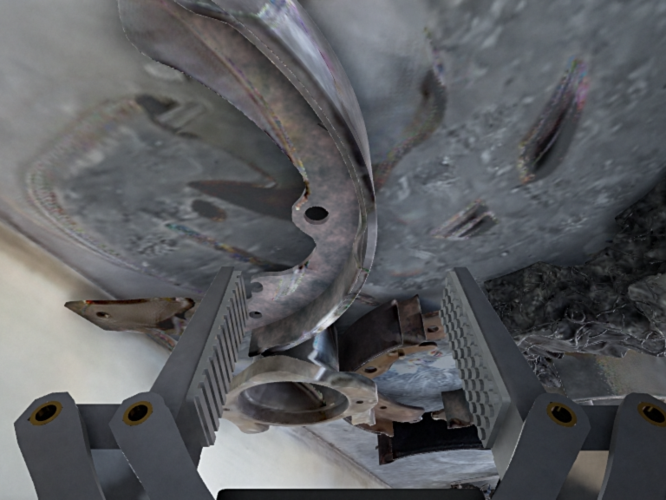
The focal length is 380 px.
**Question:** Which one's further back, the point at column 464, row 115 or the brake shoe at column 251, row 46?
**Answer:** the point at column 464, row 115

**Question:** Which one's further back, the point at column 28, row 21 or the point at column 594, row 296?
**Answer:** the point at column 594, row 296

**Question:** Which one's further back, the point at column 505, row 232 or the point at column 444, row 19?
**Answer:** the point at column 505, row 232

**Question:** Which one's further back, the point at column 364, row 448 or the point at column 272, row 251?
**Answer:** the point at column 364, row 448

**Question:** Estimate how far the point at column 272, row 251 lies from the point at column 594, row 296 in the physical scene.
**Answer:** 17.4 cm

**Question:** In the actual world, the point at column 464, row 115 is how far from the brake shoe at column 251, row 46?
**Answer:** 9.1 cm

